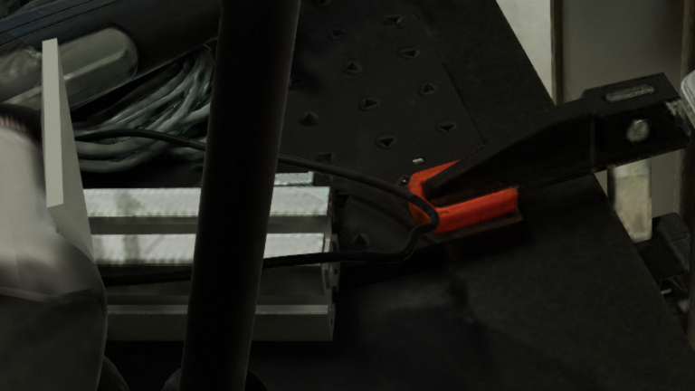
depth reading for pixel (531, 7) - 193 cm
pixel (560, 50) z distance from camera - 152 cm
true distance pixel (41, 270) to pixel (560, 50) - 108 cm
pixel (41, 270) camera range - 48 cm
